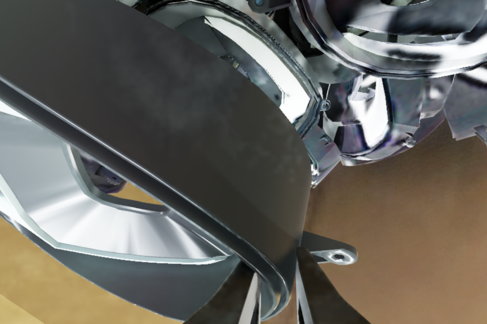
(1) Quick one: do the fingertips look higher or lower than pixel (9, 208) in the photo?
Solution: Lower.
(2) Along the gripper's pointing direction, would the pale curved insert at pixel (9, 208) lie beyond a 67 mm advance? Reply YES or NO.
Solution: NO.
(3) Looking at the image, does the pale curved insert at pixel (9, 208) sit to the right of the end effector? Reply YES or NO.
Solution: NO.
